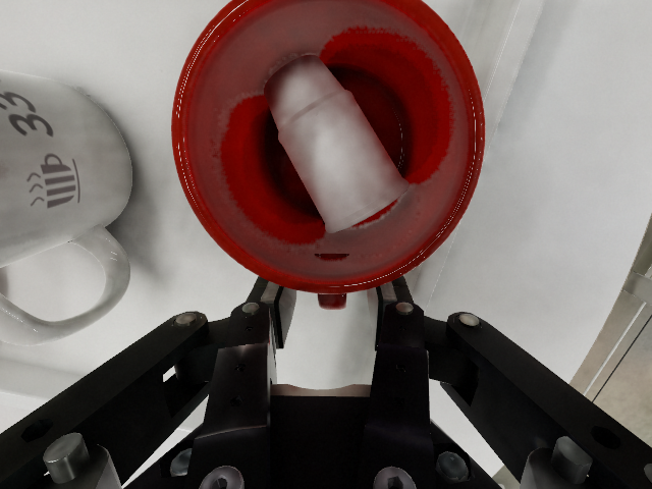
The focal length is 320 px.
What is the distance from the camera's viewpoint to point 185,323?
0.097 m

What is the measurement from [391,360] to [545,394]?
3.5cm

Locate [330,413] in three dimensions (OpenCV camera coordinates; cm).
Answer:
(0.1, 3.6, 7.0)

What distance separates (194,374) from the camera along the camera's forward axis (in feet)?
0.324

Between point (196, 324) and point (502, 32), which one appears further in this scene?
point (502, 32)

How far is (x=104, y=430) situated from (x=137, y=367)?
1.4 cm

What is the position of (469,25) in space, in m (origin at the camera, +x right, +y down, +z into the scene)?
(0.067, -0.102, 0.147)

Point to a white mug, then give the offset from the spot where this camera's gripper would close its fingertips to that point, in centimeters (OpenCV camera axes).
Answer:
(32,193), offset (-11.1, -3.4, -2.4)

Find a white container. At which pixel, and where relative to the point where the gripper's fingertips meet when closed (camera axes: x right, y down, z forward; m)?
(311,133), offset (-0.009, -0.059, -0.019)

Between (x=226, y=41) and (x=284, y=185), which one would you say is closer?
(x=226, y=41)

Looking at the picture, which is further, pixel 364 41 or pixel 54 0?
pixel 54 0

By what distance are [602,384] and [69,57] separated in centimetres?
153.9

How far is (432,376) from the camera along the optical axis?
0.324ft

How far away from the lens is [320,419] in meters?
0.069

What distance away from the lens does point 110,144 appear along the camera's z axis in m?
0.164

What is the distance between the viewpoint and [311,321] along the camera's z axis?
20.5cm

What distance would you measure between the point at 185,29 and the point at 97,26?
0.140 feet

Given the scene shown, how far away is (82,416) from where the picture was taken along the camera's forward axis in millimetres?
71

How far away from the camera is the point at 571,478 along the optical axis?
2.31 inches
